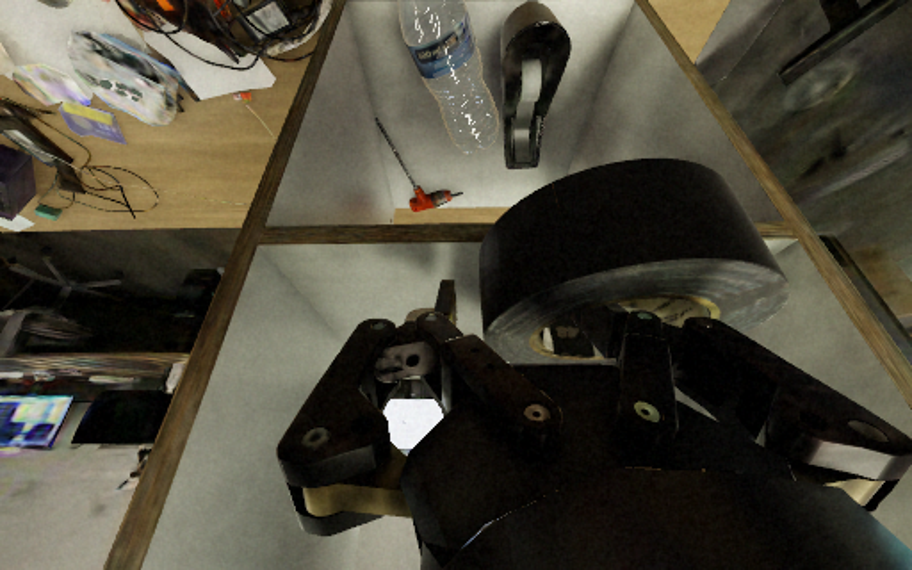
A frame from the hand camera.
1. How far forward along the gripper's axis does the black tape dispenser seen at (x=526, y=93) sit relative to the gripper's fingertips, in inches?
9.2 inches
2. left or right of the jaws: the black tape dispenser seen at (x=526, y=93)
Right
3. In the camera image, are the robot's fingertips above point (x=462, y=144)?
No
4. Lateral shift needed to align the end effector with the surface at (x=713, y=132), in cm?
Right 15.2 centimetres
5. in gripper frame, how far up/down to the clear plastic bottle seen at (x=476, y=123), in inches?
Up 3.6 inches
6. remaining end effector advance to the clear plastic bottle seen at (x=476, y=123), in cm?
25.6 centimetres
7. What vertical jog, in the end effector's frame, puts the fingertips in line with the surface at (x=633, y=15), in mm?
Up 189 millimetres
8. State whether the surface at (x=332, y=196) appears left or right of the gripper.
Left
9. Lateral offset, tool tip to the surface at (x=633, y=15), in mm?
Right 151 millimetres
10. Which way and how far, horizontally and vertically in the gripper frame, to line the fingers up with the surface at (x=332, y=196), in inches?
Left 5.3 inches, up 1.2 inches
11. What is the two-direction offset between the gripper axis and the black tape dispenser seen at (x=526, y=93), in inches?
Right 1.8 inches, up 4.7 inches
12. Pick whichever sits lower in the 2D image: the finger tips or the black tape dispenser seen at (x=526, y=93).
The finger tips
